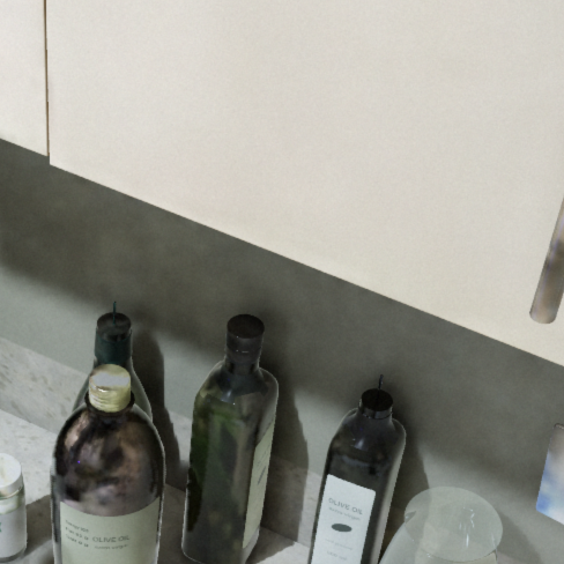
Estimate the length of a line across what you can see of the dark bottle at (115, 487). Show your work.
True size ≈ 9.5 cm
Opposite edges: (49, 487), (164, 487)
Size in pixels = 164 - 49 = 115 px
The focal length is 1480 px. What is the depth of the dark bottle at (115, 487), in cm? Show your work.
Depth = focal length × true size / size in pixels = 1480 × 9.5 / 115 = 122.3 cm
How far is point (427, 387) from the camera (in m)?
1.178
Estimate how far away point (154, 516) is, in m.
1.248
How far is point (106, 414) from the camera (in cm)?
116.7
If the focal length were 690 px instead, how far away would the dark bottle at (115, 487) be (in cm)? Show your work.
Depth = focal length × true size / size in pixels = 690 × 9.5 / 115 = 57.0 cm
